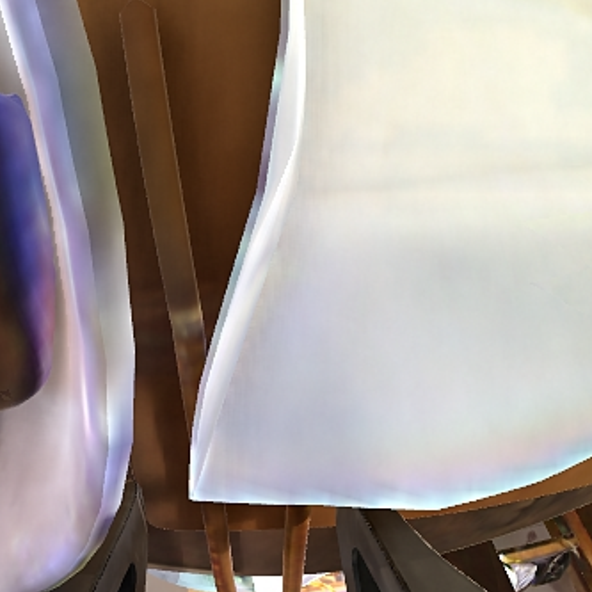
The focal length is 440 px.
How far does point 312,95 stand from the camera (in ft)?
0.16

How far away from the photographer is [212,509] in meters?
0.10

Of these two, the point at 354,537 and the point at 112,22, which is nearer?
the point at 112,22

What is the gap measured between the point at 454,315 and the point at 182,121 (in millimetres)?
49

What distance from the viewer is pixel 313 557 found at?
14.8cm

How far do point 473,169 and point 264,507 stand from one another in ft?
0.32

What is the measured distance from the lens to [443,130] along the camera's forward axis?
0.05 m

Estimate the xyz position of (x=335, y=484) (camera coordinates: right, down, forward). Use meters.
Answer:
(0.004, 0.018, 0.039)

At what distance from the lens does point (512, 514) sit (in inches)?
6.11

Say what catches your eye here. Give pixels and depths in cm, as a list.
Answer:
- wooden chopstick [168,201]: 6.3 cm

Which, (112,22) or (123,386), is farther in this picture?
(112,22)

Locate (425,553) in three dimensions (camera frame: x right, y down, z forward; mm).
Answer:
(24, 43, 63)

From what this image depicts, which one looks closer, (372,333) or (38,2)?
(38,2)

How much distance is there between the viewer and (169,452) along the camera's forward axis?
0.312 ft

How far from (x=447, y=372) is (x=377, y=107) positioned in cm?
3.2

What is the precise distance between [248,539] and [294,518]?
0.152 feet

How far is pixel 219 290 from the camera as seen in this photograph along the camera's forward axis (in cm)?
7.8

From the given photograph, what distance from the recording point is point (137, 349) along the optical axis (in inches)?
3.20
